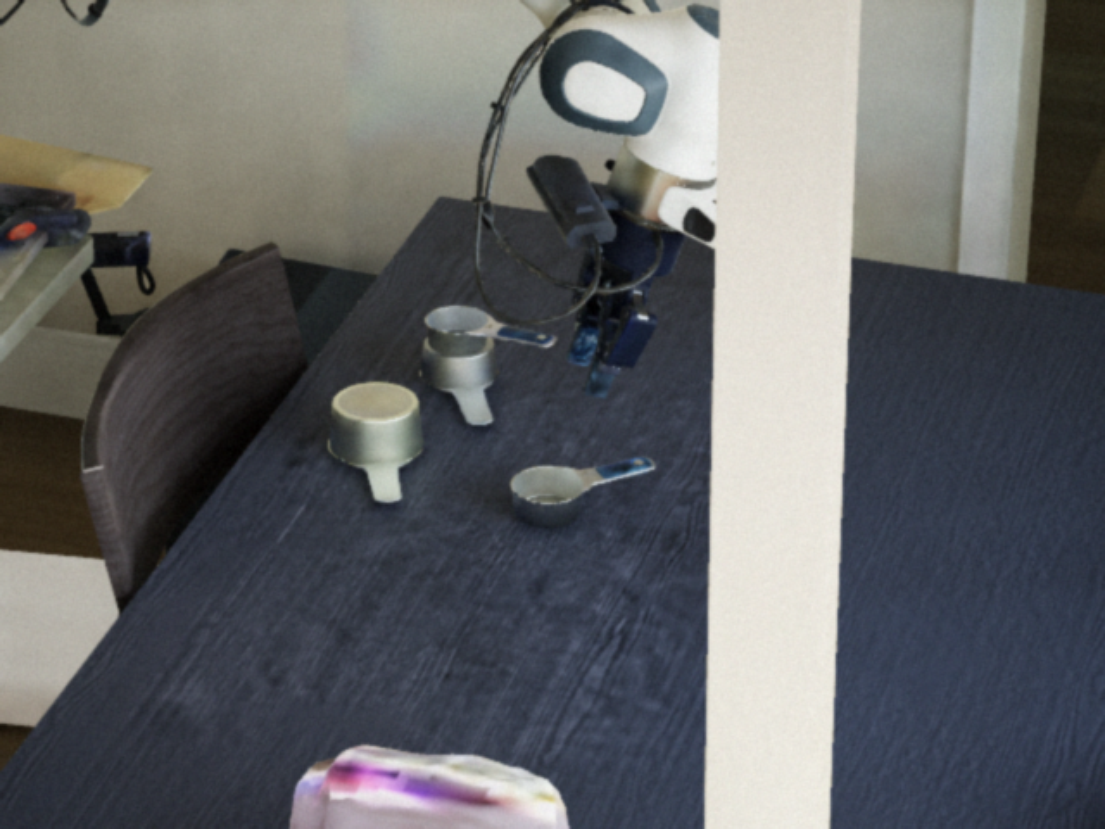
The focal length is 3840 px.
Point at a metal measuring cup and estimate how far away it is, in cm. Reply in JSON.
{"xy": [435, 373], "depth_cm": 359.8}
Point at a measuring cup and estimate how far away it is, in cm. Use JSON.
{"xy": [563, 487], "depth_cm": 342.7}
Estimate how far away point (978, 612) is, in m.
3.28
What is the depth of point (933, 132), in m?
4.54
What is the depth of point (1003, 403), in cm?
359.6
